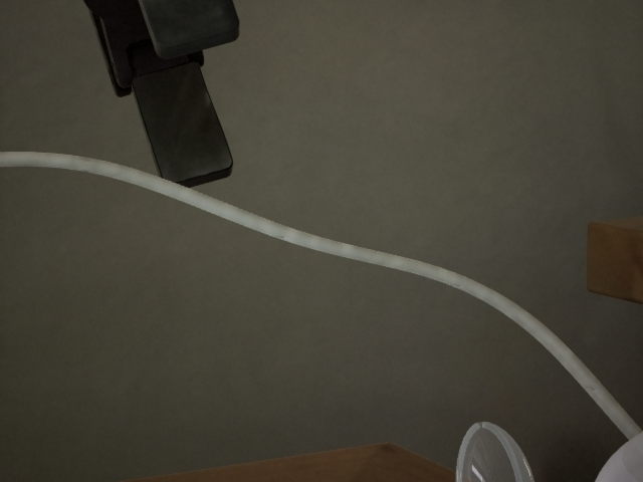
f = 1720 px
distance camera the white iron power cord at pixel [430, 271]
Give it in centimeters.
41.8cm
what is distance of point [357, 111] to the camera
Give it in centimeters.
104.6cm
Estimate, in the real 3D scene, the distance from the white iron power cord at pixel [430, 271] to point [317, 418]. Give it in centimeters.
65.4cm
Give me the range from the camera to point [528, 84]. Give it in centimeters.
110.5cm
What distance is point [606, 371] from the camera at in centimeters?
116.8cm
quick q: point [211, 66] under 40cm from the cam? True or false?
False
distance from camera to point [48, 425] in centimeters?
97.8cm
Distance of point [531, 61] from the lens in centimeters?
110.4cm
